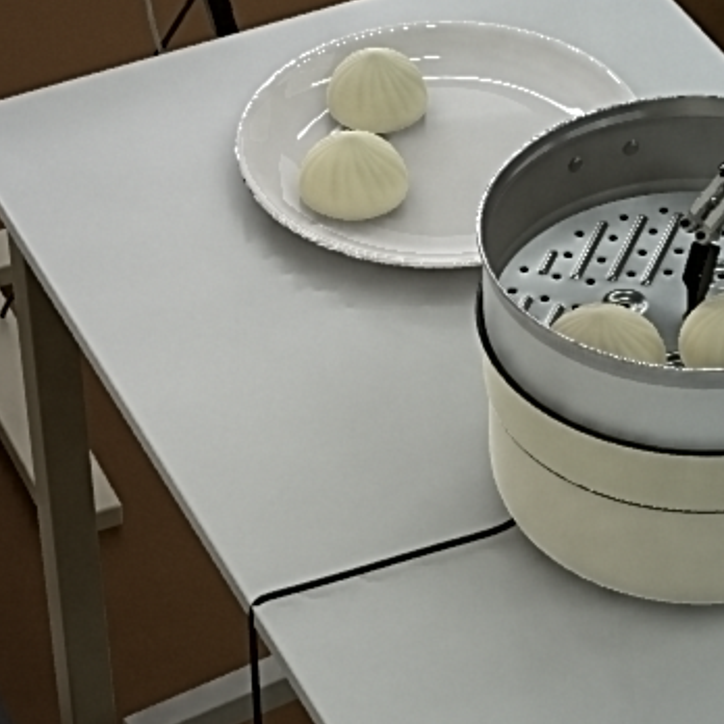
The range from the camera to point (633, 452) is 2.43 metres.
The range from the camera to the cream cooking vessel seen at (697, 473) is 2.43 metres.
The range from the camera to the cream baozi seen at (360, 192) is 2.83 metres.
The range from the camera to point (348, 541) is 2.58 metres.
